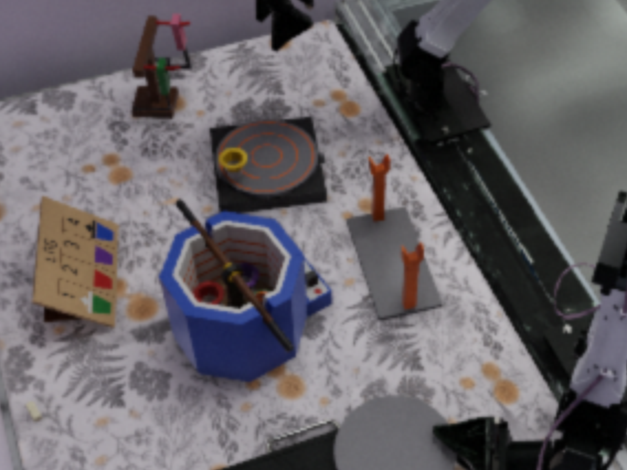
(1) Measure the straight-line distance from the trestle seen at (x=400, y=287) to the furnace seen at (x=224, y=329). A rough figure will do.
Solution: 0.3 m
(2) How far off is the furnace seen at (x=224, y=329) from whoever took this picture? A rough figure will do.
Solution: 1.4 m
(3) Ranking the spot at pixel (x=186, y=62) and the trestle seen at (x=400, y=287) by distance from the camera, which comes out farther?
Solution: the spot at pixel (x=186, y=62)
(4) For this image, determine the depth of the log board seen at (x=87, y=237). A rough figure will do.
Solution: 1.7 m
